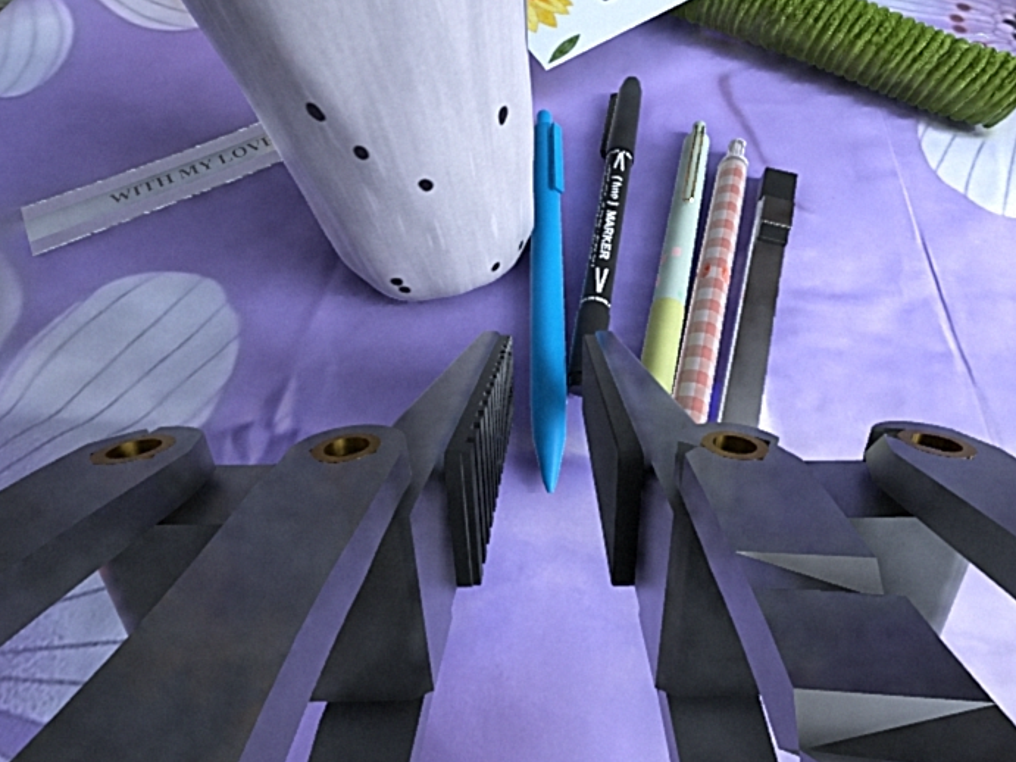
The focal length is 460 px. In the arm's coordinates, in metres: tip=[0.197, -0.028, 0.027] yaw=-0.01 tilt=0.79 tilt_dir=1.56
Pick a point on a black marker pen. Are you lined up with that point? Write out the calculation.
Black marker pen: pixel (606, 264)
Where the gripper would land if lowered vertically: (548, 393)
Error right in the picture ≈ 0.018 m
Error up in the picture ≈ 0.043 m
Picture right, in the arm's axes = (cos(yaw), sin(yaw)) = (cos(-0.01), sin(-0.01)) = (1.000, -0.010)
Picture up, in the arm's axes = (-sin(yaw), cos(yaw)) = (0.010, 1.000)
Move = error right × picture right + error up × picture up = 0.018 × (1.000, -0.010) + 0.043 × (0.010, 1.000) = (0.018, 0.043) m
New position = tip + move = (0.197, -0.028) + (0.018, 0.043) = (0.215, 0.015) m
Distance to move = √(0.018² + 0.043²) = 0.047 m
Lined up (within 0.02 m)? 0.047 ≥ 0.02, so no
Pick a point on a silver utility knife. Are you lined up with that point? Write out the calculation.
Silver utility knife: pixel (743, 355)
Where the gripper would land if lowered vertically: (548, 393)
Error right in the picture ≈ 0.057 m
Error up in the picture ≈ 0.015 m
Picture right, in the arm's axes = (cos(yaw), sin(yaw)) = (cos(-0.01), sin(-0.01)) = (1.000, -0.010)
Picture up, in the arm's axes = (-sin(yaw), cos(yaw)) = (0.010, 1.000)
Move = error right × picture right + error up × picture up = 0.057 × (1.000, -0.010) + 0.015 × (0.010, 1.000) = (0.057, 0.014) m
New position = tip + move = (0.197, -0.028) + (0.057, 0.014) = (0.254, -0.014) m
Distance to move = √(0.057² + 0.014²) = 0.059 m
Lined up (within 0.02 m)? 0.059 ≥ 0.02, so no
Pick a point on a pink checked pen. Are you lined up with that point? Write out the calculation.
Pink checked pen: pixel (705, 352)
Where the gripper would land if lowered vertically: (548, 393)
Error right in the picture ≈ 0.044 m
Error up in the picture ≈ 0.012 m
Picture right, in the arm's axes = (cos(yaw), sin(yaw)) = (cos(-0.01), sin(-0.01)) = (1.000, -0.010)
Picture up, in the arm's axes = (-sin(yaw), cos(yaw)) = (0.010, 1.000)
Move = error right × picture right + error up × picture up = 0.044 × (1.000, -0.010) + 0.012 × (0.010, 1.000) = (0.044, 0.012) m
New position = tip + move = (0.197, -0.028) + (0.044, 0.012) = (0.241, -0.016) m
Distance to move = √(0.044² + 0.012²) = 0.046 m
Lined up (within 0.02 m)? 0.046 ≥ 0.02, so no
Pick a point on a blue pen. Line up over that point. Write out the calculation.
Blue pen: pixel (552, 317)
Where the gripper would land if lowered vertically: (548, 393)
Error right in the picture ≈ 0.001 m
Error up in the picture ≈ 0.024 m
Picture right, in the arm's axes = (cos(yaw), sin(yaw)) = (cos(-0.01), sin(-0.01)) = (1.000, -0.010)
Picture up, in the arm's axes = (-sin(yaw), cos(yaw)) = (0.010, 1.000)
Move = error right × picture right + error up × picture up = 0.001 × (1.000, -0.010) + 0.024 × (0.010, 1.000) = (0.001, 0.024) m
New position = tip + move = (0.197, -0.028) + (0.001, 0.024) = (0.198, -0.004) m
Distance to move = √(0.001² + 0.024²) = 0.024 m
Lined up to begin with (within 0.02 m)? 0.024 ≥ 0.02, so no
